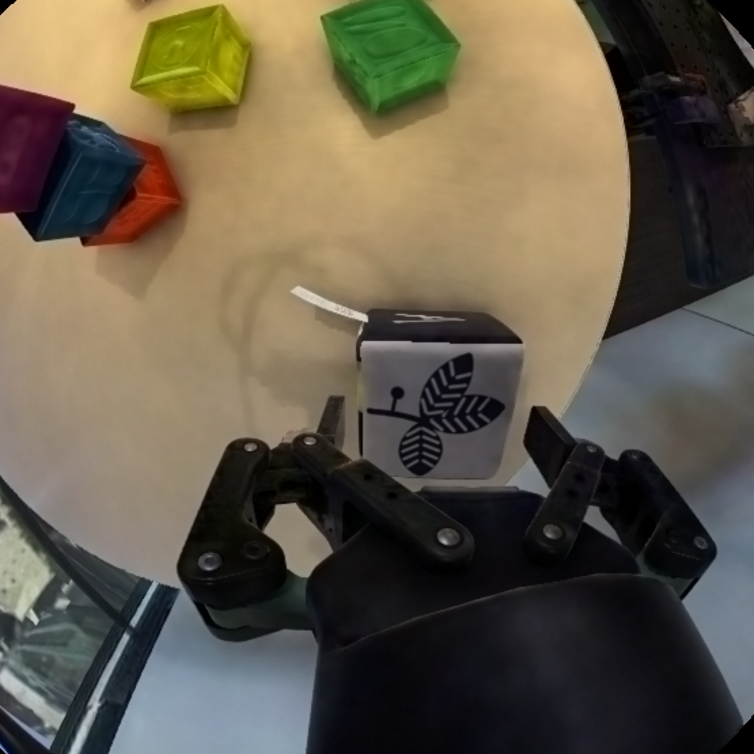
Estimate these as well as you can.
**I'm trying to aim at pixel (124,504) — tell me the sideways and up/down shift.**
Left: 30.6 cm, down: 17.0 cm

**Would the yellow-green cube at pixel (180,72) remain out ahead of the end effector after it moves 1 cm forward?**
Yes

**Before grasping the yellow-green cube at pixel (180,72), what lateral and vertical alignment move is needed?**
Left: 14.0 cm, up: 18.9 cm

**I need to know whether the green cube at pixel (368,34) is less than 8 cm from the hand's fingertips.**
No

**Looking down the gripper's axis, how far ahead of the tips is pixel (495,34)?**
About 7.8 cm

**If the end effector should aim straight at pixel (495,34), what in-plane move is needed?**
Right: 5.1 cm, up: 24.4 cm

**wrist camera: gripper needs up or down to point at pixel (429,252)?**
Up

